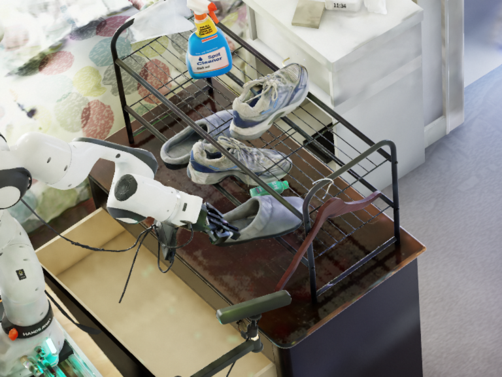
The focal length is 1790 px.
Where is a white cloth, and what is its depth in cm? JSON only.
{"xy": [171, 12], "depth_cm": 481.1}
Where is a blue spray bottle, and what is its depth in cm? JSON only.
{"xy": [214, 48], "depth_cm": 463.9}
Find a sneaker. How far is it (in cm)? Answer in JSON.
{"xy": [258, 95], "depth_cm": 450.2}
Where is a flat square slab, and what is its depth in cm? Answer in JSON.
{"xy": [313, 12], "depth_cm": 545.4}
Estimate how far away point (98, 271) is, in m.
5.091
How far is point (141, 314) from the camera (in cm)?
497.0
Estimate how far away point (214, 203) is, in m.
4.837
